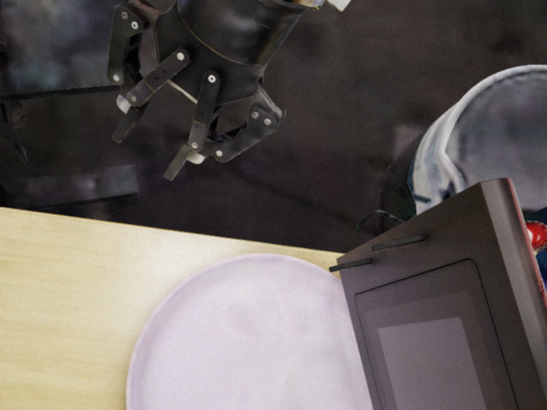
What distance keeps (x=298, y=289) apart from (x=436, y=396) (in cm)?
21.3

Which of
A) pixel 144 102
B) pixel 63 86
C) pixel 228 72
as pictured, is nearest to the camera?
pixel 228 72

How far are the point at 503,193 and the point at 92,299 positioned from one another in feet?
1.281

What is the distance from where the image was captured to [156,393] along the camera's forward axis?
0.563 meters

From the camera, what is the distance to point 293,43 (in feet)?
5.401

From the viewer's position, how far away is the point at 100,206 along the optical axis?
1.428 metres

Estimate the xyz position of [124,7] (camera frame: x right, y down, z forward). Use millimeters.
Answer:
(-101, -134, 424)

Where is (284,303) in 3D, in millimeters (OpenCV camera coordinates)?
(11, 96, 609)

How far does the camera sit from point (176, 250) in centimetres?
60.6

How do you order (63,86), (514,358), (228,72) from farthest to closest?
1. (63,86)
2. (228,72)
3. (514,358)

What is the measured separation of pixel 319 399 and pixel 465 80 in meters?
1.337

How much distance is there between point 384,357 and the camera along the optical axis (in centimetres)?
50.7

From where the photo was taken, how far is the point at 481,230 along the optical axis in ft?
1.109

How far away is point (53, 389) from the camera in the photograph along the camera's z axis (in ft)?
1.805

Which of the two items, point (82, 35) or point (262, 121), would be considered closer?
point (262, 121)

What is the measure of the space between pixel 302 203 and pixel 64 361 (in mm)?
1013

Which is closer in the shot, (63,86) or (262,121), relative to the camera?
(262,121)

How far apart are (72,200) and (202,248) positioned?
0.774 m

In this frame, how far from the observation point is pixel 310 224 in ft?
4.972

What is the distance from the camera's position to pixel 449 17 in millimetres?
1769

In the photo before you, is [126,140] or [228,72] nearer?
[228,72]

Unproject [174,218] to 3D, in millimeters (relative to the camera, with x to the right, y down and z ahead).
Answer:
(-231, 32, 1454)

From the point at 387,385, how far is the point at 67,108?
1185 millimetres
